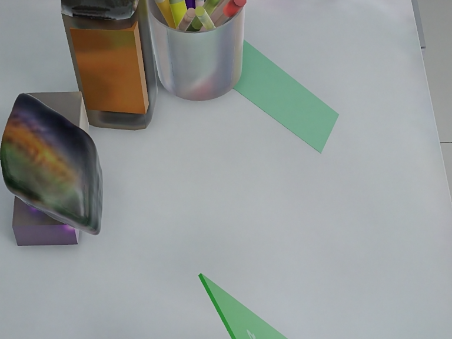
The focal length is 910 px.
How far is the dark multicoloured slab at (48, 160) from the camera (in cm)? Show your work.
Actual size ~ 8.8 cm
Edges: (2, 136), (102, 188)
Size in the image = sqrt((102 - 2)**2 + (188 - 136)**2) = 113 px
Depth = focal length * actual size / size in the image = 910 * 8.8 / 113 = 70.9 cm
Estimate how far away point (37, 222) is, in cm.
74.1
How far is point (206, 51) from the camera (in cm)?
79.1
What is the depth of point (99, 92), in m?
0.790
